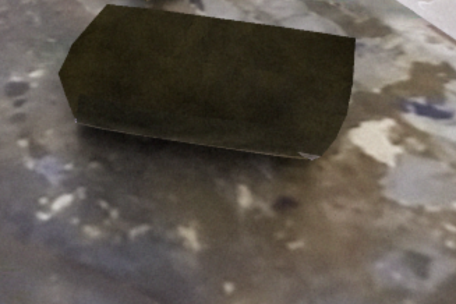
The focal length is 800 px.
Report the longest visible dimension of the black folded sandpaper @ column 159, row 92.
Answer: Approximately 8.7 cm.
